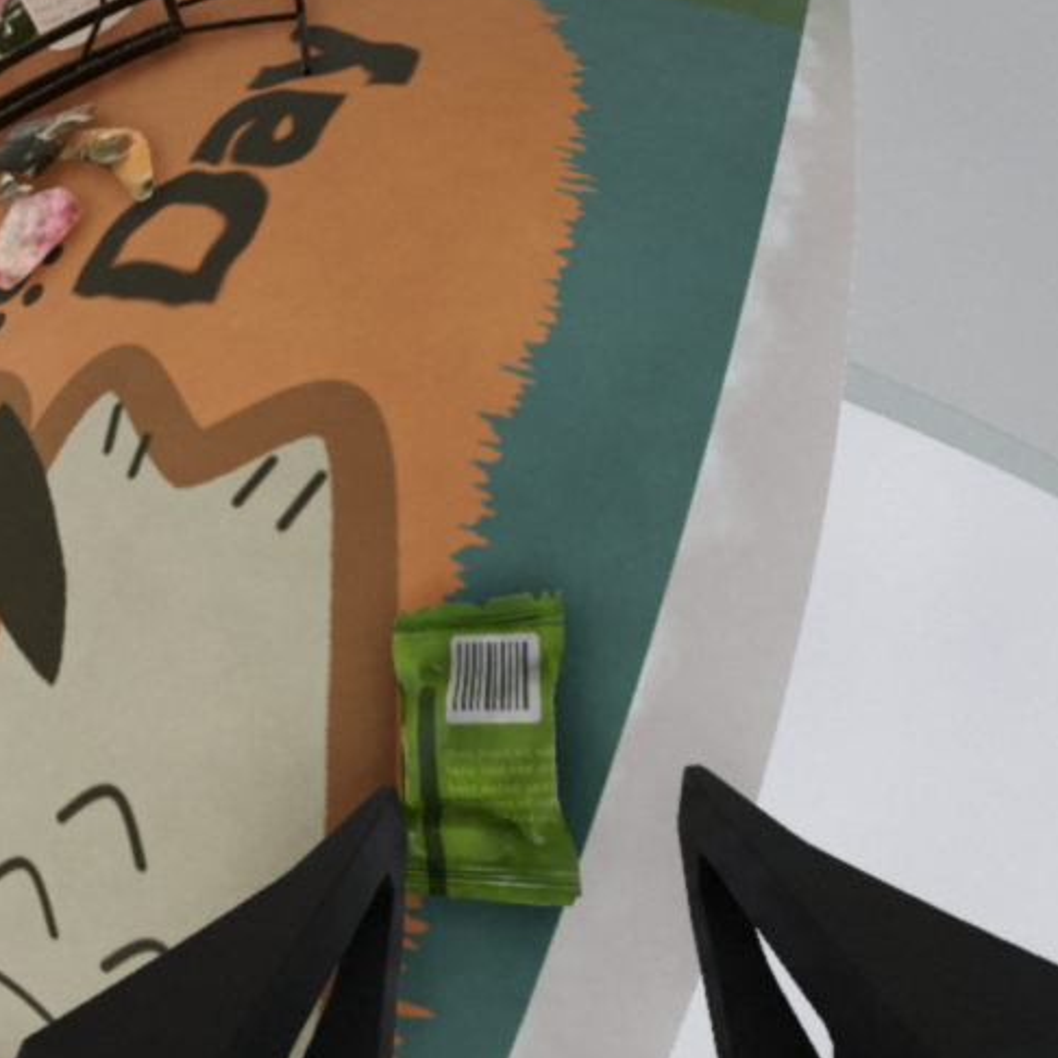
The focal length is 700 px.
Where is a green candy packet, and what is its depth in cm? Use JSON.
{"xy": [495, 795], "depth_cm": 11.5}
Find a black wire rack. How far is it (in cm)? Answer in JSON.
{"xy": [162, 33], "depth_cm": 17.3}
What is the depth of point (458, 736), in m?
0.117
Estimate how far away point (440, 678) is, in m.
0.126
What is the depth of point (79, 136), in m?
0.165
